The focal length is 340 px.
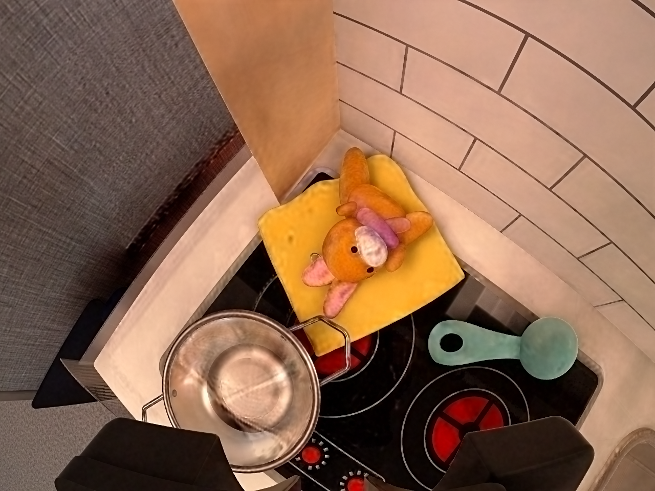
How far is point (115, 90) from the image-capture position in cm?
19.3

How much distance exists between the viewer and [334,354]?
0.682ft

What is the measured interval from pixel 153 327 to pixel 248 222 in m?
0.107

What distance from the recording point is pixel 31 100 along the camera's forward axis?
0.140 meters

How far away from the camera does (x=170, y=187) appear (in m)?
0.310

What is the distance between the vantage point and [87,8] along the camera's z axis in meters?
0.134

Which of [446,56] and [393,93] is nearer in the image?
[446,56]

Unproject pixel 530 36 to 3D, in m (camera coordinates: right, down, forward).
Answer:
(0.076, -0.078, 0.094)

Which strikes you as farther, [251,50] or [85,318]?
[85,318]

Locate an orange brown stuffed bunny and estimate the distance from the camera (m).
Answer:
[357, 241], 0.191 m

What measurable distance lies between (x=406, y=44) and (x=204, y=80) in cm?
19.3

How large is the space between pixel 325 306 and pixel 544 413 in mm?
172

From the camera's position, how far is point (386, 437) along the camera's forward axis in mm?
190

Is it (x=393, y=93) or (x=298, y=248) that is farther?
(x=298, y=248)

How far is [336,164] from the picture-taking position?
25.0 centimetres

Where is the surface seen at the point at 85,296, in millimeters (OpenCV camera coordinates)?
(-243, 52, 280)

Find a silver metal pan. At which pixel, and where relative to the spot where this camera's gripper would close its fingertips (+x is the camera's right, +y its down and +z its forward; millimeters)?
[261, 413], offset (-45, 2, 72)

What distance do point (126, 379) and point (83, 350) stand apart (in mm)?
152

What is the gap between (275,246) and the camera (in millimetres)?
224
